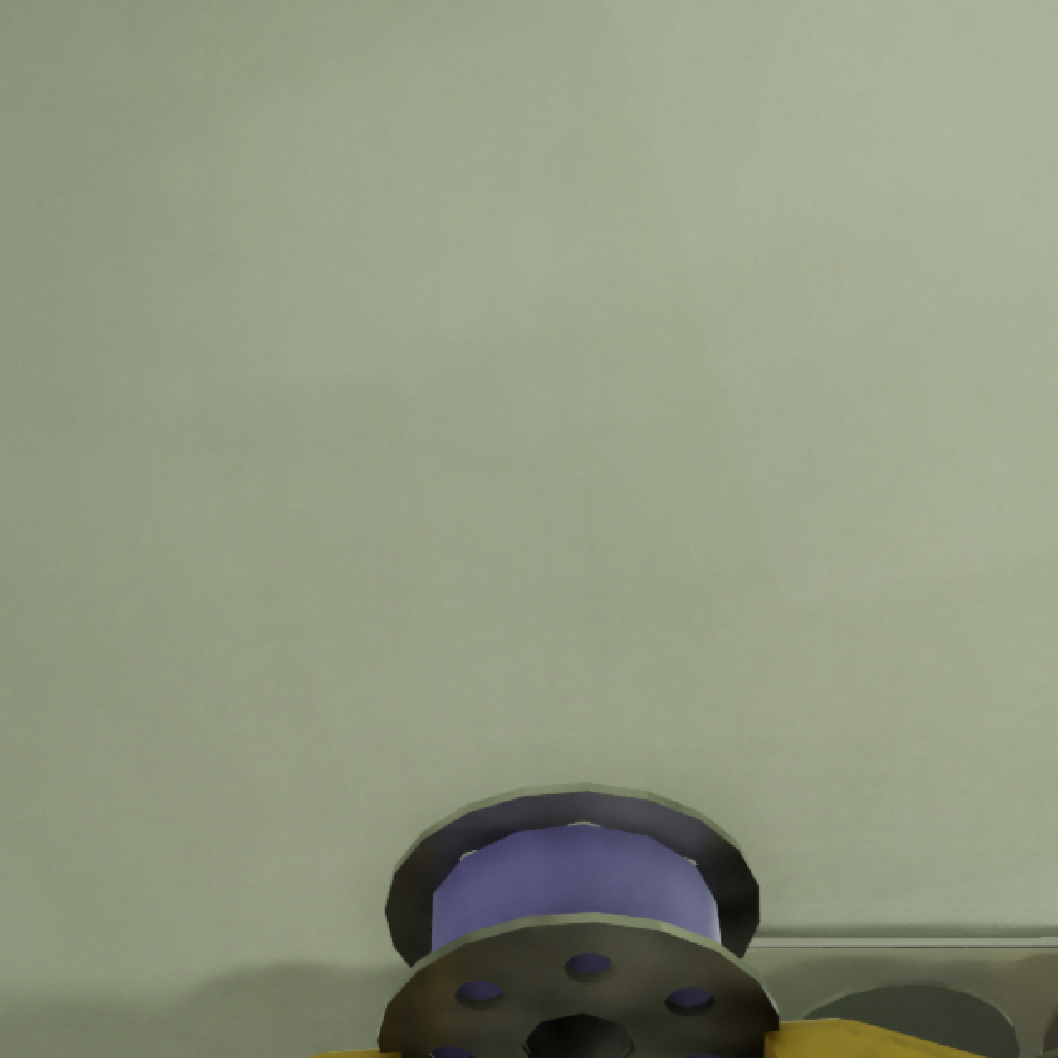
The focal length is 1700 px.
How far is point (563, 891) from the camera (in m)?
0.09
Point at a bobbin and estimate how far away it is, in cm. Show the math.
Pixel: (633, 1000)
Edge pixels: (410, 968), (753, 968)
Span in pixels = 753 - 410 = 343 px
True span ~ 1.7 cm
Distance = focal length * true span / span in pixels = 1700 * 1.7 / 343 = 8.4 cm
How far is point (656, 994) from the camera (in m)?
0.09
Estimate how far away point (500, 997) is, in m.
0.09
